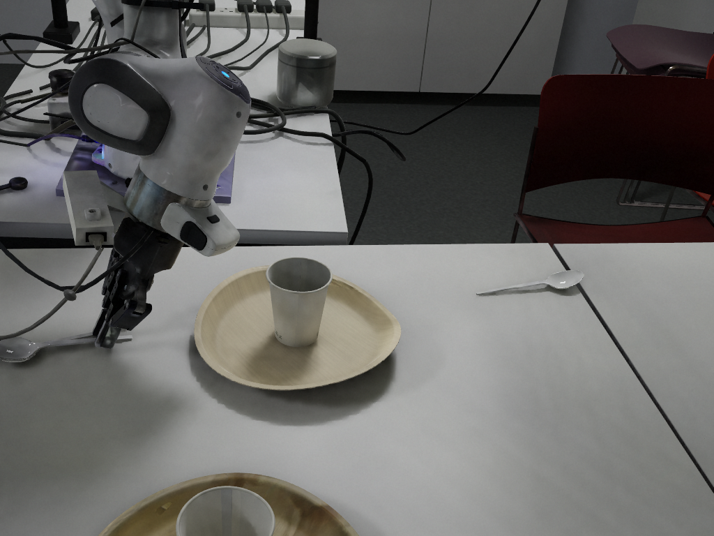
How far does the camera sit from the white spoon at (16, 348)? -> 95.1cm
Please determine how far apart the white spoon at (16, 348) and the spot at pixel (508, 264) are. -> 67.8cm
Depth order question: does the white cup at (298, 312) come after the grey cylindrical canister at (295, 64) going away from the camera? (yes/no) -> no
Who's farther from the camera here, the spot at pixel (339, 294) or the spot at pixel (353, 488)? -> the spot at pixel (339, 294)
